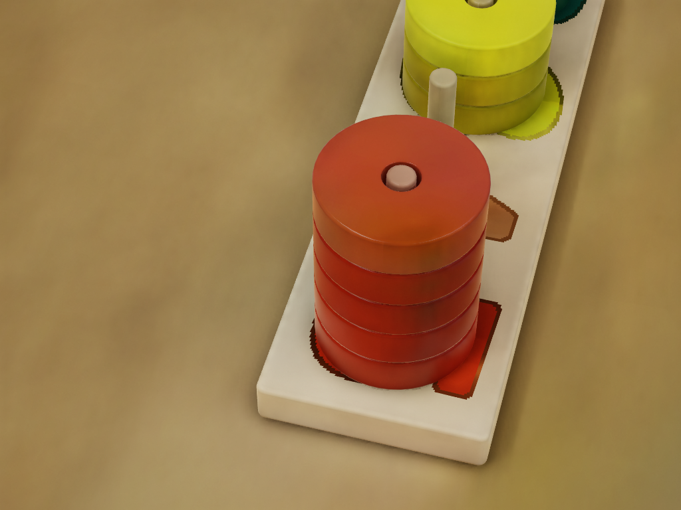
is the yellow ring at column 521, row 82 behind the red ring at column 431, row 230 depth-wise Yes.
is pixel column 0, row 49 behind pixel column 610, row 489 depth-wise Yes.
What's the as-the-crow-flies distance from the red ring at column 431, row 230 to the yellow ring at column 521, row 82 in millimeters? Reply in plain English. Looks like 91 millimetres.
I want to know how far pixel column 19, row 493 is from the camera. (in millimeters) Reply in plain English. It's roughly 378 millimetres from the lens.
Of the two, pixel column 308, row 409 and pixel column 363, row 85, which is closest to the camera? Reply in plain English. pixel column 308, row 409
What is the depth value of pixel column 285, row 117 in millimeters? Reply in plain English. Estimated at 454 millimetres.
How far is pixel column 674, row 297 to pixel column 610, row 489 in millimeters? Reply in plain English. Roughly 59 millimetres in a straight line.
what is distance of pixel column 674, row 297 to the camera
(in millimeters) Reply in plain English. Estimated at 414 millimetres.
